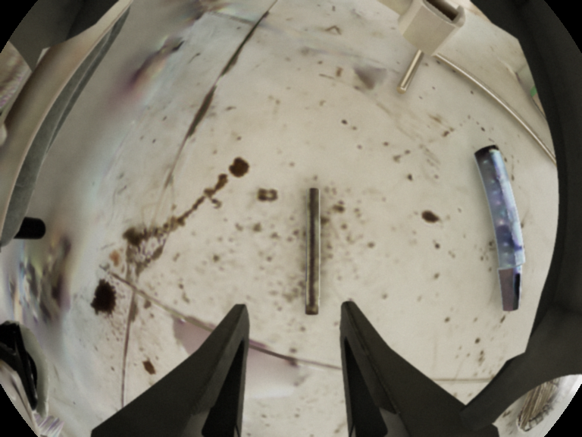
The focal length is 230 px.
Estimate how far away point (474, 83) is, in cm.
16.9
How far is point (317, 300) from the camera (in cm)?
14.1
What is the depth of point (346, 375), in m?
0.08
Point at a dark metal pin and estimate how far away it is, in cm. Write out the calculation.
Position in the image: (313, 242)
Edges: (312, 314), (313, 188)
Size in pixels = √((313 - 312)² + (314 - 188)²) = 126 px
Physical size ≈ 8.3 cm
Distance from the camera = focal length × physical size / size in pixels = 230 × 8.3 / 126 = 15.2 cm
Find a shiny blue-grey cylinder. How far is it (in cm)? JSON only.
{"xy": [511, 241], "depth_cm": 12.2}
